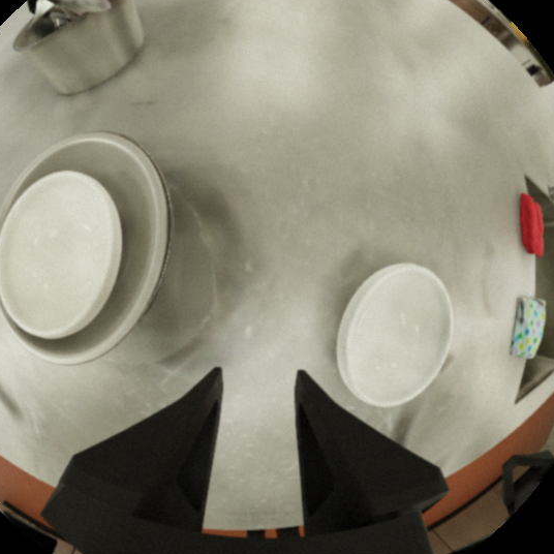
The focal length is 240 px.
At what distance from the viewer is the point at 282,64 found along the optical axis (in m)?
0.210

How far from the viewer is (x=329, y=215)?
0.217 meters

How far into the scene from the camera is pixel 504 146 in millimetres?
293

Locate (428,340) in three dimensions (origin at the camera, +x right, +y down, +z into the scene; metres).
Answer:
(0.152, 0.064, 0.207)

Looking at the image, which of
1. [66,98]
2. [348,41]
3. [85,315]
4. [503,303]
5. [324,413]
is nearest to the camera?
[324,413]

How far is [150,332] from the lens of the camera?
18.9cm

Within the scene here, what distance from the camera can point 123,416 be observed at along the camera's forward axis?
0.181m

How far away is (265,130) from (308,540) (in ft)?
0.852

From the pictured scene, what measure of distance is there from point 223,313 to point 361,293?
4.39 inches

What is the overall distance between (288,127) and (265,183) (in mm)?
69

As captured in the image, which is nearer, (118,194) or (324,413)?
(324,413)

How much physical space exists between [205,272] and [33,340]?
0.156m

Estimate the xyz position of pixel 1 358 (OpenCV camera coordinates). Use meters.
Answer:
(-0.338, 0.108, 0.148)

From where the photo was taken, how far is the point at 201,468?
0.068 m

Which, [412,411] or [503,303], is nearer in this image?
[412,411]

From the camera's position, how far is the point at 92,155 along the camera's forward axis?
0.459 ft

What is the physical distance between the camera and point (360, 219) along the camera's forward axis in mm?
222
